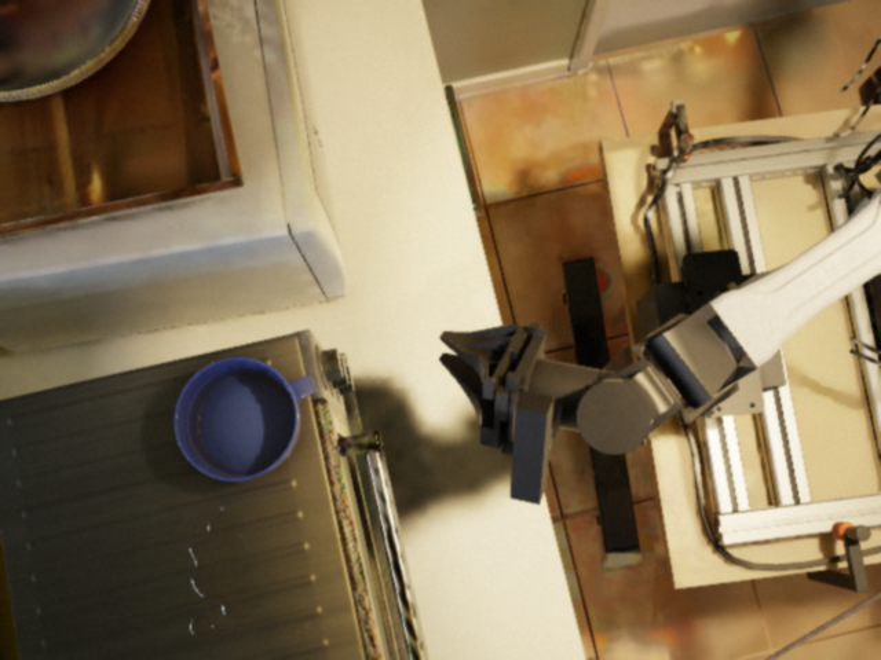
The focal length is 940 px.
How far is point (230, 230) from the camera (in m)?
0.84
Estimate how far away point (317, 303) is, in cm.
114.2
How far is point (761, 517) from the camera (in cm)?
120.4
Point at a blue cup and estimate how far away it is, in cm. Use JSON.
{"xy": [225, 411], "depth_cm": 83.9}
